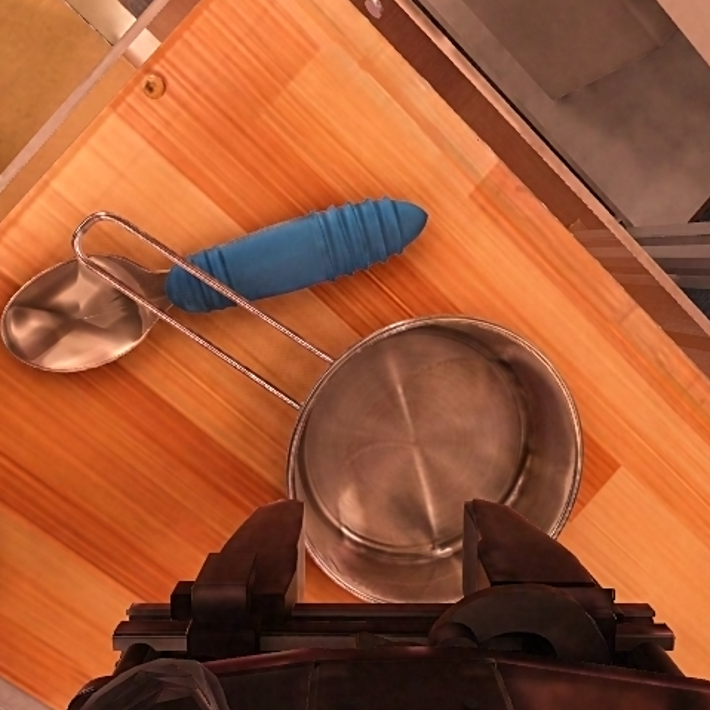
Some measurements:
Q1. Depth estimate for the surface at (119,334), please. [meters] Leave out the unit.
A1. 0.204

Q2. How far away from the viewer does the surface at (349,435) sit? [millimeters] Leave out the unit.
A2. 227

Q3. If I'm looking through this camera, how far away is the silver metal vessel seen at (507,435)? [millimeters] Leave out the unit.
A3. 239

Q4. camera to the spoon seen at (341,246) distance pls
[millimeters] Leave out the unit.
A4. 203

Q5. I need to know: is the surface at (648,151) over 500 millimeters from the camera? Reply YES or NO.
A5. YES.

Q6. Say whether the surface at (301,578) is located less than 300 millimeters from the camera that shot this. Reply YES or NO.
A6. YES.

